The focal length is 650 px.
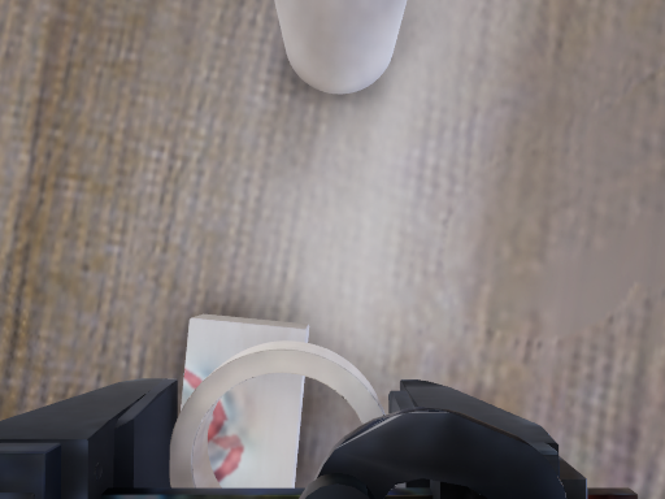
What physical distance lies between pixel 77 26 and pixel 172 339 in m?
0.089

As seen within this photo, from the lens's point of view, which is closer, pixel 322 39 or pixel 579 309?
pixel 322 39

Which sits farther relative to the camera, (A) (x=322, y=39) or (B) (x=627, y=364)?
(B) (x=627, y=364)

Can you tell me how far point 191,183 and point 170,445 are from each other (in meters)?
0.079

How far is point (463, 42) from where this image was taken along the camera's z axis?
177mm

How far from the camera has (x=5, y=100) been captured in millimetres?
177

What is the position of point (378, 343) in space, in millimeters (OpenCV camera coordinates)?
(12, 25, 175)

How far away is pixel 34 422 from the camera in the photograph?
0.091 meters

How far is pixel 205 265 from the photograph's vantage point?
0.176 m

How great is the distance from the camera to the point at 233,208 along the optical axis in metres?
0.176

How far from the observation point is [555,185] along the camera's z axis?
176mm

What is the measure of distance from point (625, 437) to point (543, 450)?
111 mm

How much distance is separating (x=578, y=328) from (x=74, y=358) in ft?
0.443

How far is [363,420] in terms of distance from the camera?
11.9 cm

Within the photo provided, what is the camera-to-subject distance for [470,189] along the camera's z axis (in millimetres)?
176

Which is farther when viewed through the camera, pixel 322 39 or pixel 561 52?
pixel 561 52

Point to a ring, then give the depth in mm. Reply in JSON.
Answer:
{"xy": [342, 376], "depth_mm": 120}

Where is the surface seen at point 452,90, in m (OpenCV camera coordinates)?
(0.032, -0.043, 0.177)
